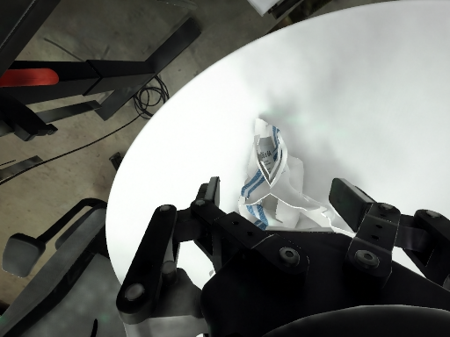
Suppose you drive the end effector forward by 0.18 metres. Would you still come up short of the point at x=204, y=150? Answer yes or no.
no
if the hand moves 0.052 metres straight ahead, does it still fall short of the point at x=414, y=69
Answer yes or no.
yes
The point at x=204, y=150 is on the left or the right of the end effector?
left
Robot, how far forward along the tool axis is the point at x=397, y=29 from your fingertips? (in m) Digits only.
0.113
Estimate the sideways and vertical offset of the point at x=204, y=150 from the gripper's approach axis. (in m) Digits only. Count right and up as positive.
(-0.075, -0.014)
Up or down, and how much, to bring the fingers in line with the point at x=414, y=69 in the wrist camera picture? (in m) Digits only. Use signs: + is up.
+0.091
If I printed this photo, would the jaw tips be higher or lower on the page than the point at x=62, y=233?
higher
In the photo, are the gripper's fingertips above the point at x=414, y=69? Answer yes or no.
no
